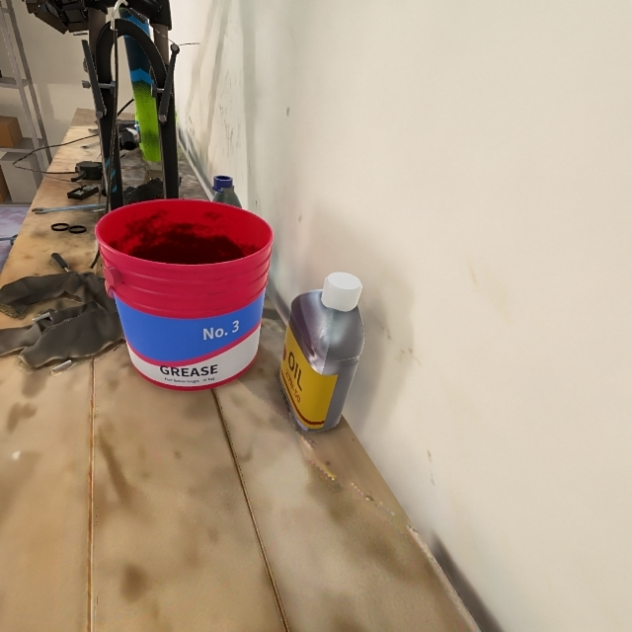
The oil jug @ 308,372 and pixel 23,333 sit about 421 mm from each other.
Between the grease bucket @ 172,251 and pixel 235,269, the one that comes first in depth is pixel 235,269.
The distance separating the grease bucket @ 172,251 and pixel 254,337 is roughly 186 mm.
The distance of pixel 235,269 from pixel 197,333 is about 90 mm.
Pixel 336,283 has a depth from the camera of 353 mm.
